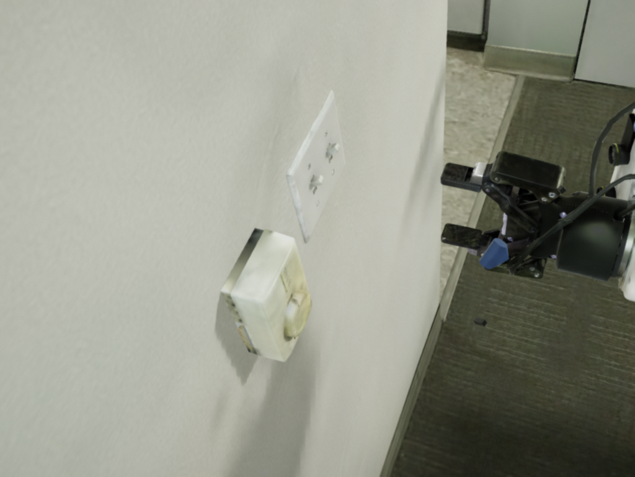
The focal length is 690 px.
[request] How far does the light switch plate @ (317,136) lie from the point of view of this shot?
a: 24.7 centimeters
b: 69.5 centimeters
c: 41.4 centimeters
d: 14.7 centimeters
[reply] b
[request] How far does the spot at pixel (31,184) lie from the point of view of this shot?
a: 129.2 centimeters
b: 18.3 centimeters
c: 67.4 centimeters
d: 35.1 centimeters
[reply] d
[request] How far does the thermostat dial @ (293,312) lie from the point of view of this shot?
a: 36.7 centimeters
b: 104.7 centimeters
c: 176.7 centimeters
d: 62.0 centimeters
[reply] d
